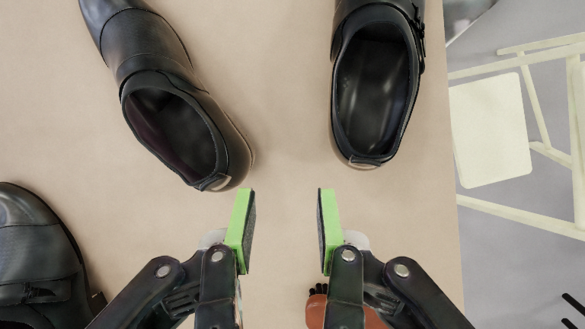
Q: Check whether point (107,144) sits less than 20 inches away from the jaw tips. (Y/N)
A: Y
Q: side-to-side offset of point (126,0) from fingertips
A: left 6.5 inches
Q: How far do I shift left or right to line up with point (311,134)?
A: right 1.0 inches
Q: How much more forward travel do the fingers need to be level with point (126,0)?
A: 8.1 inches
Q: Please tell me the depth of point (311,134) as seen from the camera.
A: 12.3 inches
